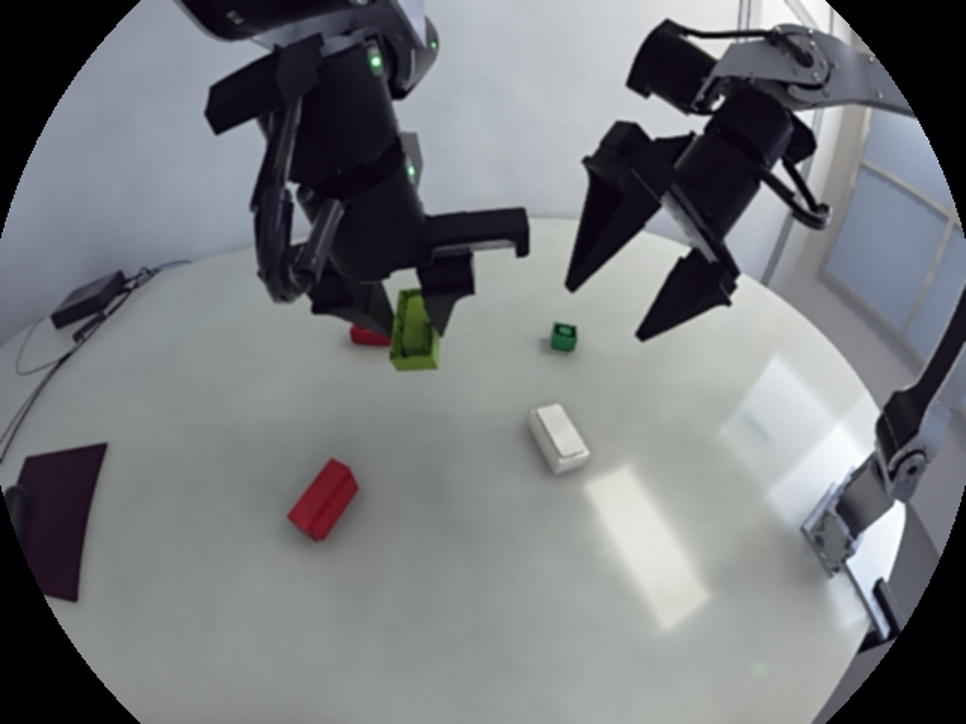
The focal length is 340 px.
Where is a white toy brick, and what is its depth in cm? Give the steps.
Pixel: (557, 424)
Opposite edges: (540, 446), (574, 428)
Apparent size = √((574 − 540)² + (446 − 428)²) = 38 px
Physical size ≈ 3.7 cm
Distance from the camera = focal length × physical size ÷ apparent size = 340 × 3.7 ÷ 38 = 33.1 cm
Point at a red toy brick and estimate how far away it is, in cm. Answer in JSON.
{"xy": [320, 498], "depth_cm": 22.5}
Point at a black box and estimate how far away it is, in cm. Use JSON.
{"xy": [101, 294], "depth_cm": 42.4}
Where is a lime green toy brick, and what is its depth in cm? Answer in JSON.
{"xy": [417, 337], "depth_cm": 24.1}
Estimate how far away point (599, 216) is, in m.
0.19
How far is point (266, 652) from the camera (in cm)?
14.8
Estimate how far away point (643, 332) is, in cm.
24.7
